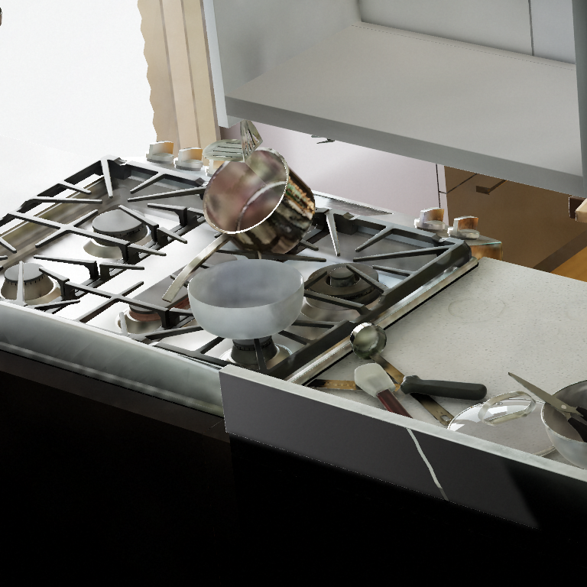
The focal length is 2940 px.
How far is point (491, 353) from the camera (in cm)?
446.1
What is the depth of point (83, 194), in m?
5.101
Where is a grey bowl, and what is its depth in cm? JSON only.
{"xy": [232, 303], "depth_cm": 457.0}
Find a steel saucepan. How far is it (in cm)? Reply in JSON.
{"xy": [266, 186], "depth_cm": 484.8}
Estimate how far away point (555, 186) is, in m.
3.729
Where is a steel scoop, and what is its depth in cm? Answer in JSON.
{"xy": [367, 343], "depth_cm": 448.6}
